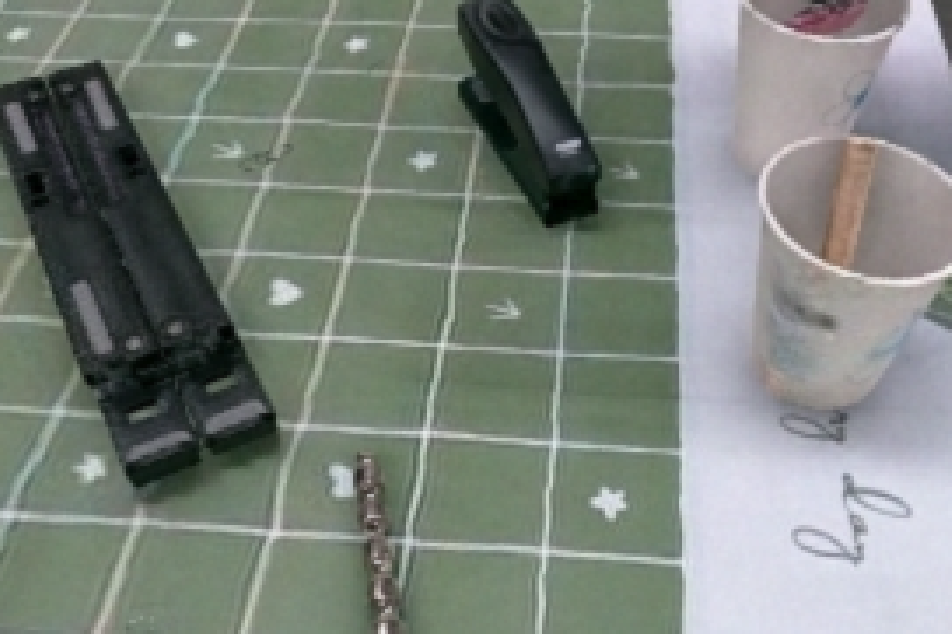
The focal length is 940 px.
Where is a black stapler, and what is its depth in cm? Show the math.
Pixel: (565, 183)
Edge pixels: (465, 0), (575, 220)
Size in the image = √((575 − 465)² + (220 − 0)²) = 246 px
Physical size ≈ 11.9 cm
Distance from the camera = focal length × physical size / size in the image = 940 × 11.9 / 246 = 45.5 cm
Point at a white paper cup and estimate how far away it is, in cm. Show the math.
Pixel: (803, 317)
Edge pixels: (756, 268), (944, 280)
Size in the image = √((944 − 756)² + (280 − 268)²) = 188 px
Physical size ≈ 6.3 cm
Distance from the camera = focal length × physical size / size in the image = 940 × 6.3 / 188 = 31.5 cm
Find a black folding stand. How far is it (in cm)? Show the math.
Pixel: (106, 348)
Edge pixels: (52, 294), (188, 235)
Size in the image = √((188 − 52)² + (294 − 235)²) = 148 px
Physical size ≈ 6.1 cm
Distance from the camera = focal length × physical size / size in the image = 940 × 6.1 / 148 = 38.7 cm
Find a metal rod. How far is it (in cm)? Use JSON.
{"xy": [365, 485], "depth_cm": 34.2}
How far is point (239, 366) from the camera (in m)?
0.38
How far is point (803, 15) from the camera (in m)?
0.41
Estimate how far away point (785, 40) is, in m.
0.39
